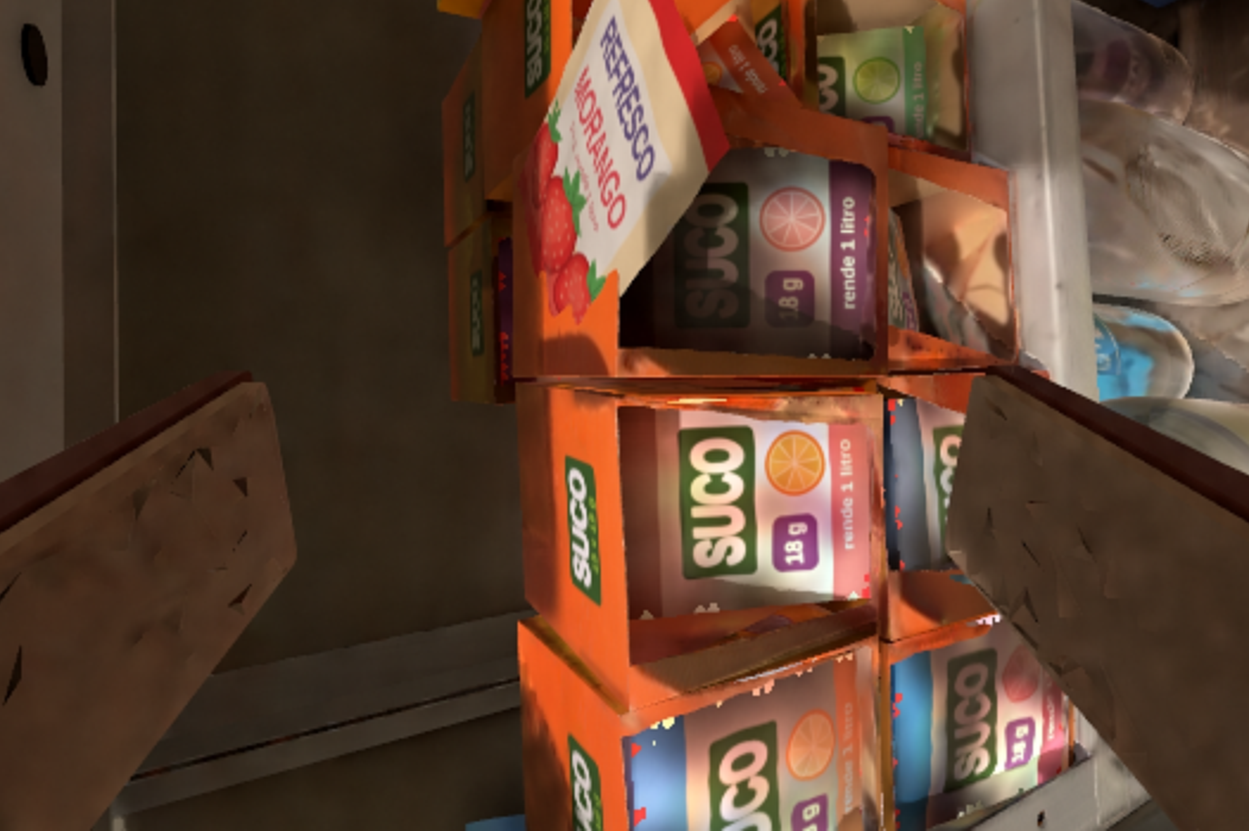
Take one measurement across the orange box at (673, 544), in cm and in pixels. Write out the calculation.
Physical span ≈ 13.4 cm
Opposite edges: (522, 547), (880, 540)
Span in pixels = √((880 - 522)² + (547 - 540)²) = 358 px
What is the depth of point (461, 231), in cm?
35.0
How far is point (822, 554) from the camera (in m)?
0.225
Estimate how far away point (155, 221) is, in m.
0.382
